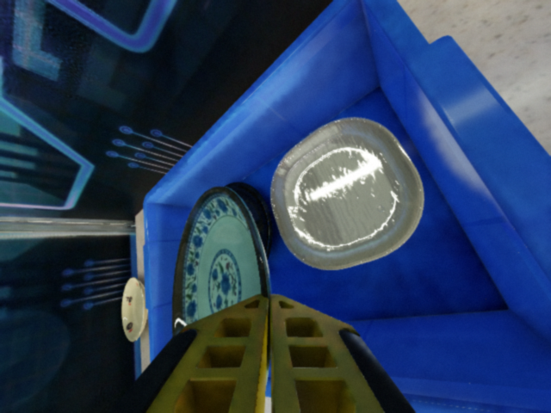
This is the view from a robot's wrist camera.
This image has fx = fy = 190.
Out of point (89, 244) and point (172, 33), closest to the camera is point (172, 33).
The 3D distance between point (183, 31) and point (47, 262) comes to 62.4 cm.
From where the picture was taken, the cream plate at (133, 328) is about 50.3 cm away.
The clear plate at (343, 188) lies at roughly 20.1 cm from the camera.
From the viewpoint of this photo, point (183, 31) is 22.4 cm away.
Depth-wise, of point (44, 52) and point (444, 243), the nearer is point (444, 243).
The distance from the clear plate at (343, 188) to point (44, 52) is 35.7 cm.
